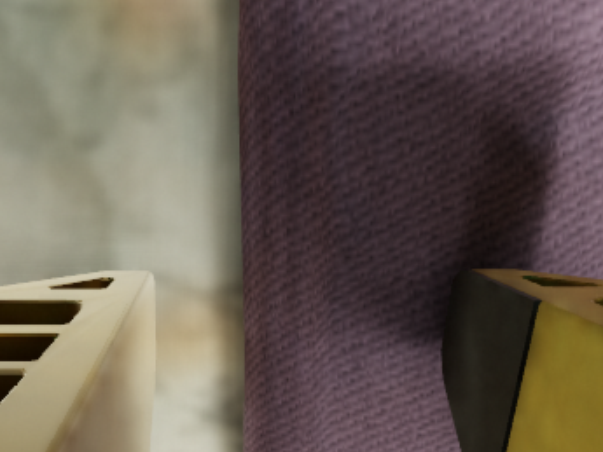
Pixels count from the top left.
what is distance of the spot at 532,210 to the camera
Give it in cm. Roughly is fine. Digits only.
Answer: 10
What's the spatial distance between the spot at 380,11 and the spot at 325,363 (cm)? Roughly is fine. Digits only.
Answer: 4
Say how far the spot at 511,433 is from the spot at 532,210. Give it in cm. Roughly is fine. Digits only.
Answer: 3
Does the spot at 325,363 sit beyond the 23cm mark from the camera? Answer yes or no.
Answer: No.
